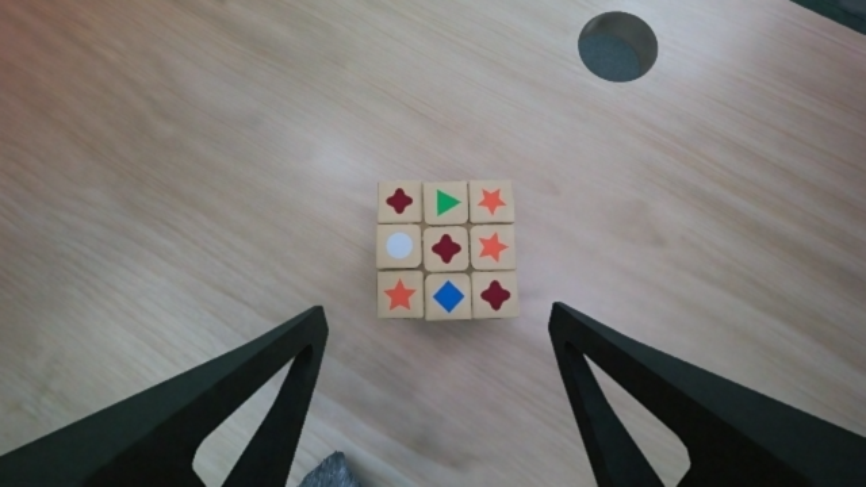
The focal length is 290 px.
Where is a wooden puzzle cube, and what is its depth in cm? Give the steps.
Pixel: (439, 242)
Edge pixels: (376, 250), (515, 250)
Apparent size = 515 − 376 = 139 px
Actual size ≈ 5.6 cm
Depth = focal length × actual size / apparent size = 290 × 5.6 / 139 = 11.7 cm
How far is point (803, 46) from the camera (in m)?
0.18
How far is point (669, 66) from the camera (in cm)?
18.5
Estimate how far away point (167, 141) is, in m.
0.19
